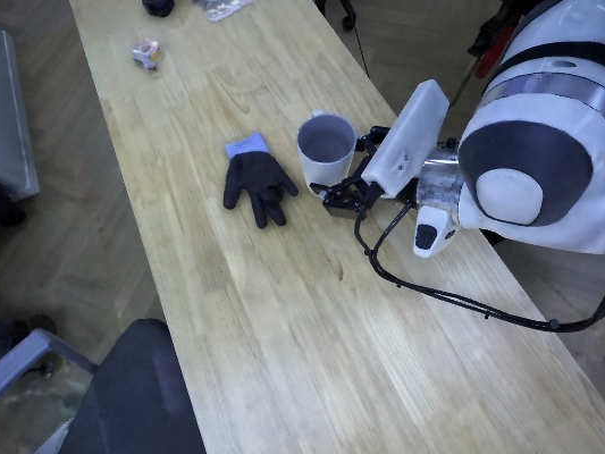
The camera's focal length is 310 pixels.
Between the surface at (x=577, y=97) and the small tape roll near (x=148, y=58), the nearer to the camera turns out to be the surface at (x=577, y=97).
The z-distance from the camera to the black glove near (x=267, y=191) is 20.8 inches.
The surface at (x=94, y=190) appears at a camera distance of 54.0 inches.
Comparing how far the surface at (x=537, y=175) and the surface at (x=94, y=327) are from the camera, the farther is the surface at (x=94, y=327).
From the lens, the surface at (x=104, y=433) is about 25.3 inches away.
